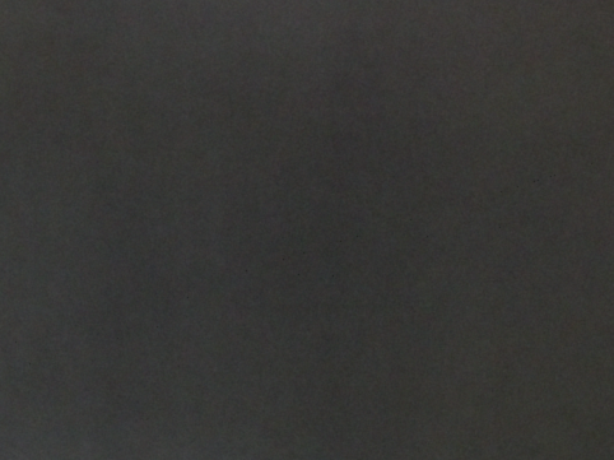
Is point x=22, y=297 at less than 40 cm from the camera? -> Yes
What's the camera depth reading for point x=385, y=451? (in cm) -> About 19.9 cm
Say whether point x=283, y=147 is located less than 25 cm from the camera that shot this. -> Yes
If you measured straight from point x=483, y=3 to point x=33, y=10 with a ruler, what would you get? (in cm) -> About 5.7 cm
Estimate the camera's range to point x=483, y=3. (in cm) -> About 17.2 cm
